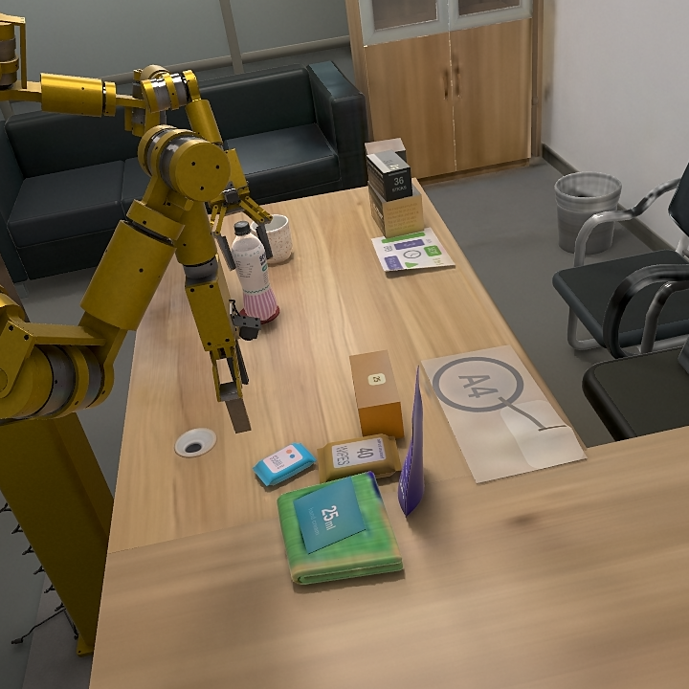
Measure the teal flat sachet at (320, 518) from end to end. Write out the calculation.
True span ≈ 9.2 cm
Edge pixels: (300, 527), (357, 503)
Span in the image = √((357 − 300)² + (527 − 503)²) = 62 px
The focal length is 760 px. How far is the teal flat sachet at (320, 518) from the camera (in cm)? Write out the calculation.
Depth = focal length × true span / span in the image = 760 × 9.2 / 62 = 112.8 cm
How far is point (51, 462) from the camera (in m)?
1.54
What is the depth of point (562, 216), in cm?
318.0
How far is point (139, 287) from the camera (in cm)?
81.1
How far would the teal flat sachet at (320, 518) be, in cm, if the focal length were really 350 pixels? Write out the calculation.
Depth = focal length × true span / span in the image = 350 × 9.2 / 62 = 51.9 cm
